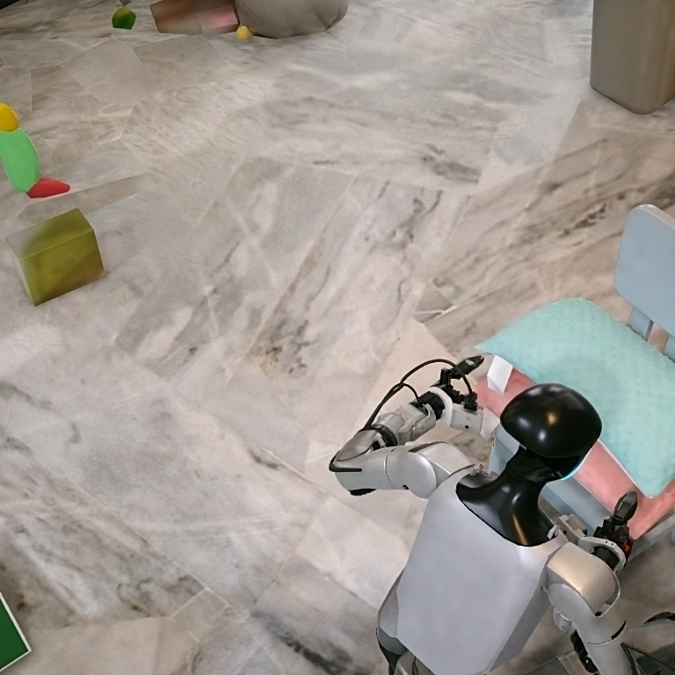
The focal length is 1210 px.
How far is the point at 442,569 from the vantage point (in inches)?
68.02

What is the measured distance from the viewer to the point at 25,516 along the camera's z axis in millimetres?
2541

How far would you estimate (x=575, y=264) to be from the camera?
117.21 inches

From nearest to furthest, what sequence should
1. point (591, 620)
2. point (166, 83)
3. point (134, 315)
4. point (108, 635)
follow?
point (591, 620)
point (108, 635)
point (134, 315)
point (166, 83)

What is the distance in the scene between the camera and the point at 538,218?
3102 mm

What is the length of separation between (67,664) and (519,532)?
1.066 metres

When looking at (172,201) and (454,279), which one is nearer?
(454,279)

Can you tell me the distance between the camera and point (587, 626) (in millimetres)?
1641

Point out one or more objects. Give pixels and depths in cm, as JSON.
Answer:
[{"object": "olive box", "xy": [55, 263], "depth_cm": 291.9}]

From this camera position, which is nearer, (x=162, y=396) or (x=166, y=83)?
(x=162, y=396)

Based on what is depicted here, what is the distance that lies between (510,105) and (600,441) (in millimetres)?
1610

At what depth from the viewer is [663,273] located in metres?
2.145

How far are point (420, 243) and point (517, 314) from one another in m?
0.341

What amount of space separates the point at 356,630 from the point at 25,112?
1968 mm

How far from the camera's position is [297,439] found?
2.646 m

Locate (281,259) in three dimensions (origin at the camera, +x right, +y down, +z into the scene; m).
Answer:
(-0.141, -0.196, 3.044)

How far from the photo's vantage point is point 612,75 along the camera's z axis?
3358mm

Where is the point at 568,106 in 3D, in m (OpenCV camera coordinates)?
(0.653, -0.653, 3.420)
